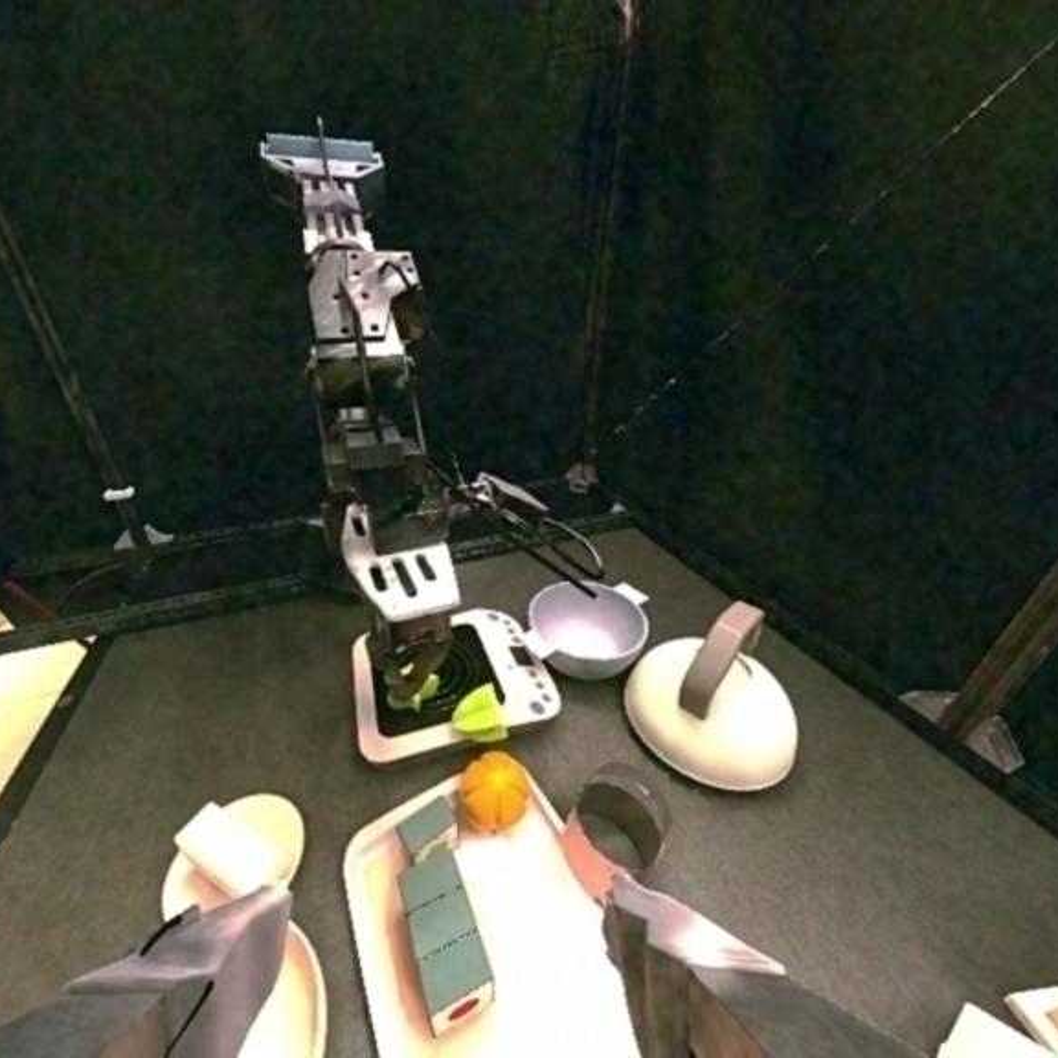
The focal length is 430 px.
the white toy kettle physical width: 0.122 metres
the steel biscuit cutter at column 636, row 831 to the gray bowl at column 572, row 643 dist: 0.194 metres
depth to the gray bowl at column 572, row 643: 0.481 metres
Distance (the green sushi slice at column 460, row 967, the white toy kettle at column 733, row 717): 0.245 metres
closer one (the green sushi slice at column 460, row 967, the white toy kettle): the green sushi slice
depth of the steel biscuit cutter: 0.309 metres
